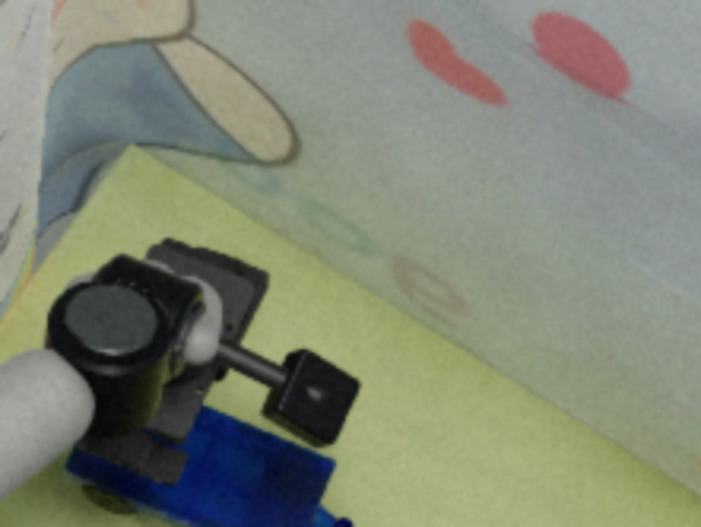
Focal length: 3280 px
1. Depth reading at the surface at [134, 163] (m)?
2.10 metres
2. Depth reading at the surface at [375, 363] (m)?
2.07 metres
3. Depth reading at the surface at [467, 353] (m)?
2.08 metres
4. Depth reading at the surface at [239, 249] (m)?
2.09 metres
